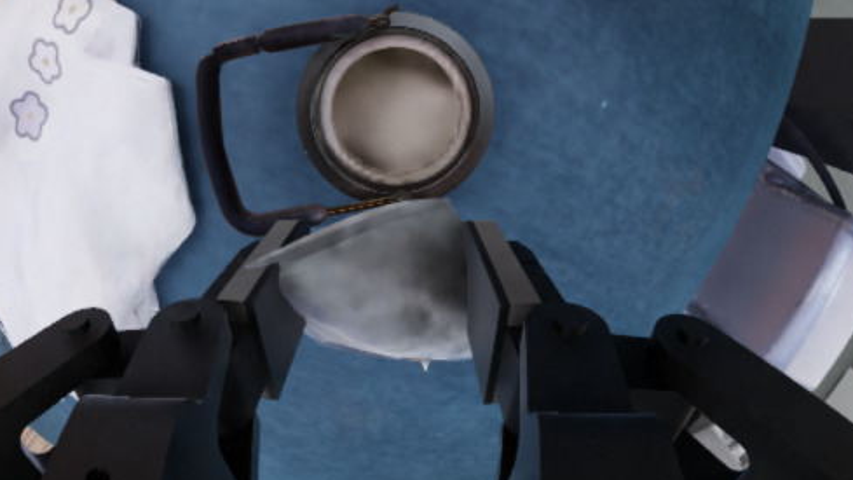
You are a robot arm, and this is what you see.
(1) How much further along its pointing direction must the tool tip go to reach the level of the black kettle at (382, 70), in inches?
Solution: About 4.9 inches
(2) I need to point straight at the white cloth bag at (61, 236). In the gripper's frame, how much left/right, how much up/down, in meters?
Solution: 0.215 meters to the left; 0.035 meters down
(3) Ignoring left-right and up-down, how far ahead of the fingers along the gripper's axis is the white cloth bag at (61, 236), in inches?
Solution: About 3.4 inches
